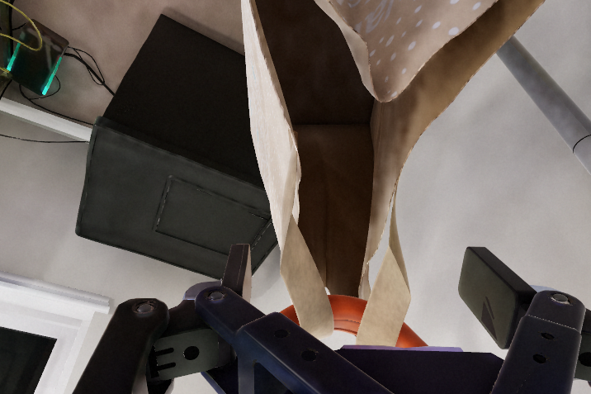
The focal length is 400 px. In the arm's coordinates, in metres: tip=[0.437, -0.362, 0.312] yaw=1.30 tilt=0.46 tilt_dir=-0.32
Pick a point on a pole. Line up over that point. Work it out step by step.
Pole: pixel (569, 116)
Going straight down, the gripper lands: above the image
Error right in the image ≈ 0.262 m
Error up in the image ≈ -0.095 m
Image right, in the arm's axes = (cos(yaw), sin(yaw)) = (cos(1.30), sin(1.30)) = (0.267, 0.964)
Image up, in the arm's axes = (-sin(yaw), cos(yaw)) = (-0.964, 0.267)
Move = error right × image right + error up × image up = 0.262 × (0.267, 0.964) + (-0.095) × (-0.964, 0.267) = (0.162, 0.227) m
Goal = tip + move = (0.437, -0.362) + (0.162, 0.227) = (0.599, -0.135) m
Length of the move = √(0.162² + 0.227²) = 0.279 m
Already lined up (within 0.02 m)? 0.279 ≥ 0.02, so no
